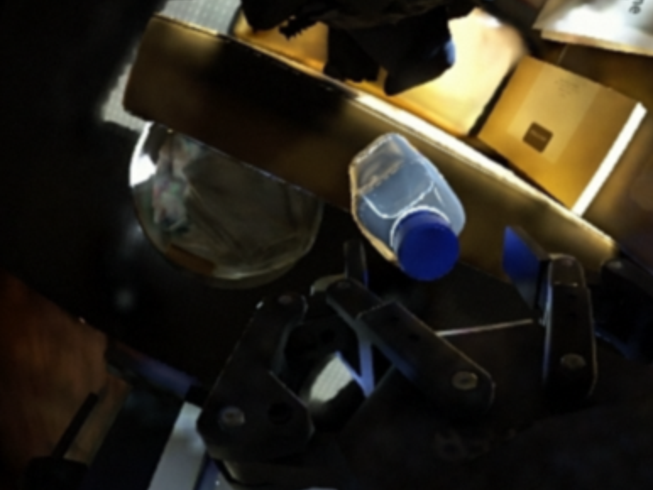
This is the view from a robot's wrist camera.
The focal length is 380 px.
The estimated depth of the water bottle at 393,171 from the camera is 22cm.
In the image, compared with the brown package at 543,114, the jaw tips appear lower.
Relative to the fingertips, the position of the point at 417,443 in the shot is lower.
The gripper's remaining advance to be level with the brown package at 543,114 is 34cm.
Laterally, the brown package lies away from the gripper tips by 23cm right.
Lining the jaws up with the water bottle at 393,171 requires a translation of 1cm left and 2cm up.
